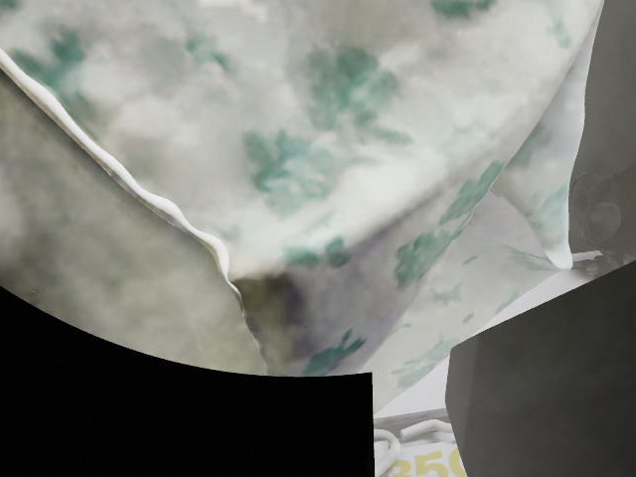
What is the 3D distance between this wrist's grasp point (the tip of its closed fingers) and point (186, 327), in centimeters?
1.8

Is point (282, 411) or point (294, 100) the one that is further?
point (294, 100)

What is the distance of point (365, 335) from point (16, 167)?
57mm

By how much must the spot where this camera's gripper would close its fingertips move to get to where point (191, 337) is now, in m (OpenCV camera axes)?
(-0.016, -0.005, 0.006)

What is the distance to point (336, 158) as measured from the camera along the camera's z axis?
9.8cm

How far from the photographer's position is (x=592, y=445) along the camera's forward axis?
6.3 centimetres

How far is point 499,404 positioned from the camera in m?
0.088

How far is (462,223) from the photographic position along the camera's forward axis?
0.372ft

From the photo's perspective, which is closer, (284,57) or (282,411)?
(282,411)

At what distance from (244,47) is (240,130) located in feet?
0.038

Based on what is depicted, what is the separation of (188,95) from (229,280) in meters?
0.026

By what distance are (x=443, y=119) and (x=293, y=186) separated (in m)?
0.024

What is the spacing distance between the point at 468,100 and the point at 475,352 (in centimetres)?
3.6

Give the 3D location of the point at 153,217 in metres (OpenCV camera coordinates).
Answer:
(-0.026, -0.003, 0.108)

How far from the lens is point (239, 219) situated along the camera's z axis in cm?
9.6

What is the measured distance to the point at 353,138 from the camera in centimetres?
9.9

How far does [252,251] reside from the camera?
9.3 cm

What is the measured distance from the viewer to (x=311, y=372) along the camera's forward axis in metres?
0.101

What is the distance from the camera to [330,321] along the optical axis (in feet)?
0.318

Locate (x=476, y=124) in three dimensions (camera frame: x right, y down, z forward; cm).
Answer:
(2.3, -1.6, 9.8)

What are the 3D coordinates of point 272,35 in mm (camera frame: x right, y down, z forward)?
(-6, -29, 96)

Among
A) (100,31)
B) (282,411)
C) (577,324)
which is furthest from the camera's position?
(100,31)

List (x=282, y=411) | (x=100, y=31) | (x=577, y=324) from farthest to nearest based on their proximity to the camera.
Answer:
1. (x=100, y=31)
2. (x=577, y=324)
3. (x=282, y=411)

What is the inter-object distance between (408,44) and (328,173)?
22 mm

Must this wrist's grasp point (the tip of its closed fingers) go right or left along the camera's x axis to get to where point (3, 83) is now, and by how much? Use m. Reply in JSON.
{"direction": "left", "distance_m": 0.036}

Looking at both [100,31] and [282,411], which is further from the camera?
[100,31]
